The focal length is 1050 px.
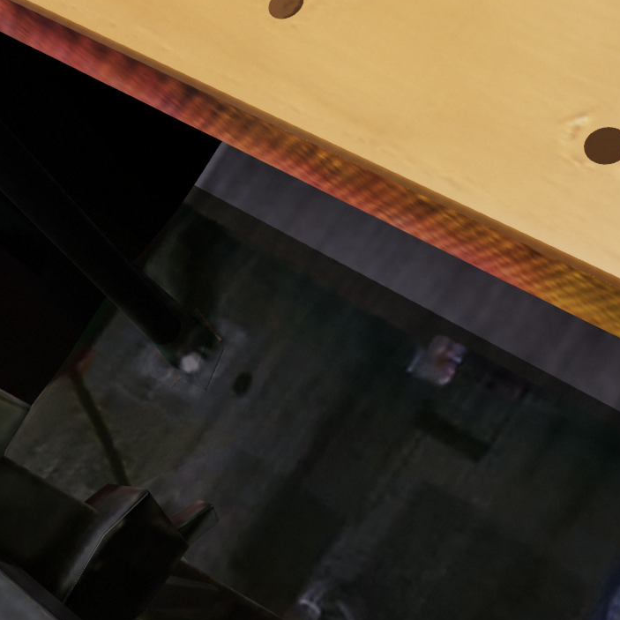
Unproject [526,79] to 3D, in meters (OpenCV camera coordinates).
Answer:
(0.044, -0.047, 0.215)

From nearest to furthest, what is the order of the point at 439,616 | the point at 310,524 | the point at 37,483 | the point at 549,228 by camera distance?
the point at 549,228, the point at 37,483, the point at 439,616, the point at 310,524

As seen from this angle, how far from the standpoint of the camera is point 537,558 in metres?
1.011

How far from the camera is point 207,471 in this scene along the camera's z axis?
1138 millimetres

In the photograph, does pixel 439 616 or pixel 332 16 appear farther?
pixel 439 616

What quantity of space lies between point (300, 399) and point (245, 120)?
0.916m

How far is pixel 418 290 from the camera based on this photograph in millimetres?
1164

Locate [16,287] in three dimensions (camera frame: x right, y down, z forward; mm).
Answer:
(-310, -24, 1117)

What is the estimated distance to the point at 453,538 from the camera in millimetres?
1040

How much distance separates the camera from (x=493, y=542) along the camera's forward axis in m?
1.028

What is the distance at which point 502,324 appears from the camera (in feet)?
3.680

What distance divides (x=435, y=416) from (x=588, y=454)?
16.1 centimetres

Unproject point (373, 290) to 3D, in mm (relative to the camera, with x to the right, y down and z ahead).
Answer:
(71, -22, 1178)

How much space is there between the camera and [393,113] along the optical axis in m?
0.220

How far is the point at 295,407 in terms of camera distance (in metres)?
1.143

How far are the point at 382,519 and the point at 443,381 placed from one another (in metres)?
0.160

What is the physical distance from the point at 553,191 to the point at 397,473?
0.901 m

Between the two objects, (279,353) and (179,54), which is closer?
(179,54)

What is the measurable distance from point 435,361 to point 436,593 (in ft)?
0.809

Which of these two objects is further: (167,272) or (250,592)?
(167,272)

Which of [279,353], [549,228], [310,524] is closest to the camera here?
[549,228]

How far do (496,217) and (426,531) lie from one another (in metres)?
0.883

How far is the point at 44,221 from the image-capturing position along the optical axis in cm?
93.5
